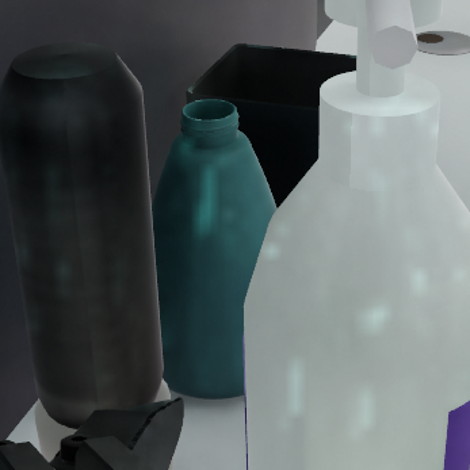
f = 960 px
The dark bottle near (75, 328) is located 15.4 cm from the end effector's fingertips.
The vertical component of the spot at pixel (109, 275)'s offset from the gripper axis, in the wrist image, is 1.6 cm up.
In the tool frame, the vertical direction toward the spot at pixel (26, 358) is down.
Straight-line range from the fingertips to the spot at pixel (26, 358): 24.2 cm.
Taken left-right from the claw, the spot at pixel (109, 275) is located 9.0 cm left.
